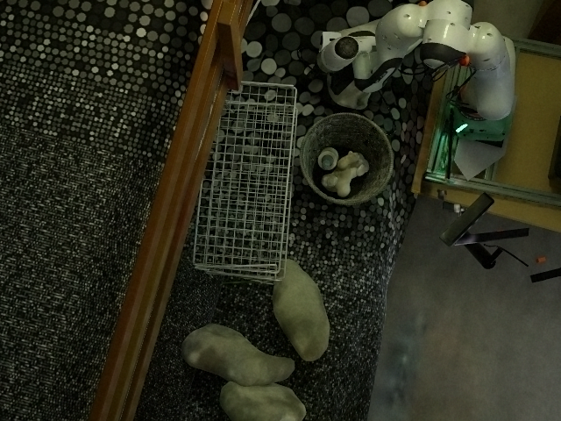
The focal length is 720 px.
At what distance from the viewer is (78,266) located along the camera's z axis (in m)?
1.479

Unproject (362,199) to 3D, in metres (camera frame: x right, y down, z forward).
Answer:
(0.244, -0.033, 2.141)

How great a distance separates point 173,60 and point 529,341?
2.212m

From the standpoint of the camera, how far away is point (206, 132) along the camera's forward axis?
1704 millimetres

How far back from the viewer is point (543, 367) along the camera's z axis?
3.091 m

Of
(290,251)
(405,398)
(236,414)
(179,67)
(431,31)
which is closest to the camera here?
(179,67)

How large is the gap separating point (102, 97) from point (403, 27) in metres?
0.821

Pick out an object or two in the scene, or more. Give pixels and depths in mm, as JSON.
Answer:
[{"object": "lumpy elongated cushion", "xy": [249, 371], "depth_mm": 2133}, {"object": "cream plush toy", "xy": [346, 167], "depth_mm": 2326}, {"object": "white wire rack", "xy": [257, 276], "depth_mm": 2218}]

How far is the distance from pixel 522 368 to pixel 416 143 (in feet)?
3.825

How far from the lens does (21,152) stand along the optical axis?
4.988 ft

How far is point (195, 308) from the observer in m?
2.240

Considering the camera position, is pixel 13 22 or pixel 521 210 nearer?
pixel 13 22

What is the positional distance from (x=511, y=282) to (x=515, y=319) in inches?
6.31

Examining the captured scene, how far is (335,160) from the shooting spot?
2309mm

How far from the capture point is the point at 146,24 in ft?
5.169

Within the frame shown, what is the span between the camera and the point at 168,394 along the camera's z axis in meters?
2.185

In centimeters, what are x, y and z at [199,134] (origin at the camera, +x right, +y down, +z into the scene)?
(-17.7, -16.5, 156.7)

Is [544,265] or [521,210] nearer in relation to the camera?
[521,210]
